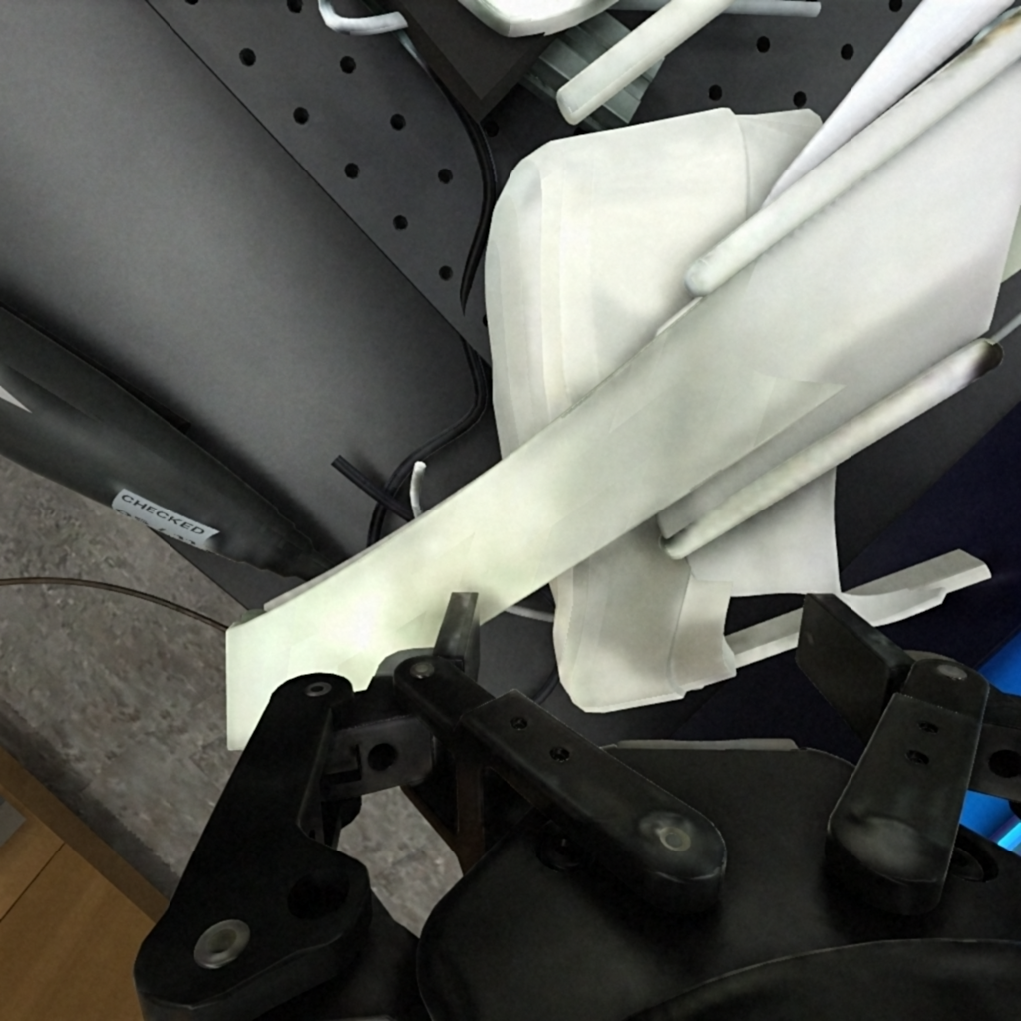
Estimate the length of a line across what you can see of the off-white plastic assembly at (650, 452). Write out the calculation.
Physical size ≈ 17.0 cm
Edges: (541, 146), (731, 676)
Size in the image = sqrt((731 - 541)^2 + (676 - 146)^2) = 563 px
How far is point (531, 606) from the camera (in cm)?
29.0
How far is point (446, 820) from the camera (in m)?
0.103
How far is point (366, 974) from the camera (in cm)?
6.5
